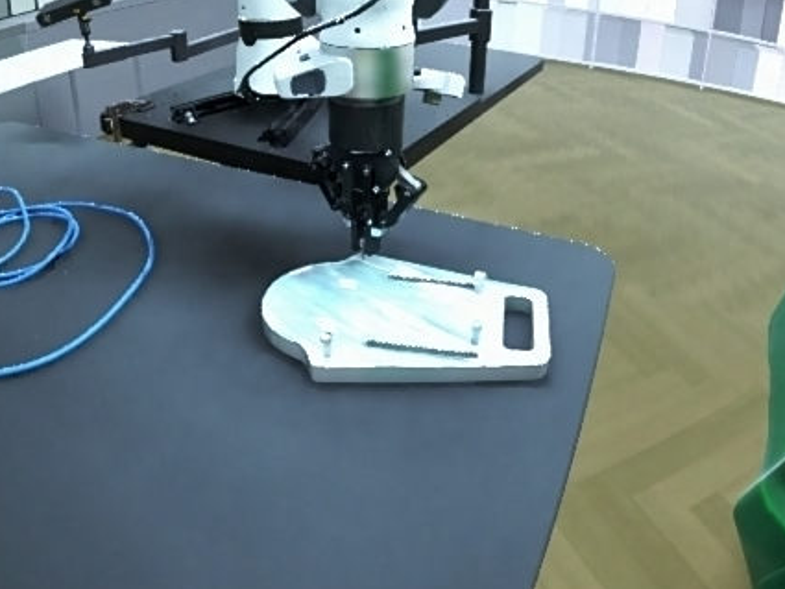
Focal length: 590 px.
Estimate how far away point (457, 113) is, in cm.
110.4
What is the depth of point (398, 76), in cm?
51.7
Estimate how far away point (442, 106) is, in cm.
114.1
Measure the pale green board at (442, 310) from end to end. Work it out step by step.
Real size: about 28.1 cm
Edges: (260, 310), (546, 310)
Size in pixels = 546 - 260 = 286 px
